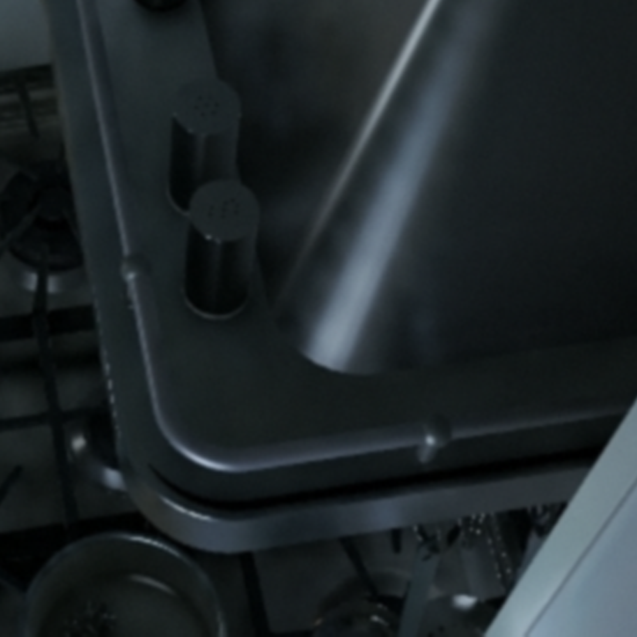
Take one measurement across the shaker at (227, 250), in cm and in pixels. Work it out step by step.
Real size ~ 3.0 cm
Endpoints: (187, 247), (254, 252)
Size in the image = sqrt((254 - 187)**2 + (252 - 247)**2) = 67 px
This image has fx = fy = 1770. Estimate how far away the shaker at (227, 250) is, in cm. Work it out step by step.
Depth = focal length * real size / size in the image = 1770 * 3.0 / 67 = 79.3 cm
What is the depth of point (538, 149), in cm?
79.4
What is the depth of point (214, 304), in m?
0.845
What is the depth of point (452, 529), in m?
1.585
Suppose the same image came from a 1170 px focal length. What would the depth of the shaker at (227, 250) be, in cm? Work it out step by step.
Depth = focal length * real size / size in the image = 1170 * 3.0 / 67 = 52.4 cm
